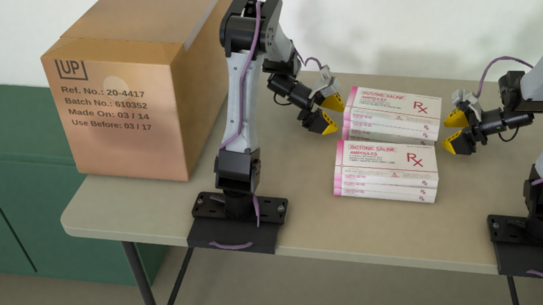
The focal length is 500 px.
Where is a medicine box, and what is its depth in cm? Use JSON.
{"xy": [392, 171], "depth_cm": 108.6}
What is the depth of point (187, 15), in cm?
114.2
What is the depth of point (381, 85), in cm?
147.5
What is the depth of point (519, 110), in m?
1.081
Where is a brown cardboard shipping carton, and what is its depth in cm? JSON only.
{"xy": [156, 41], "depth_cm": 104.5}
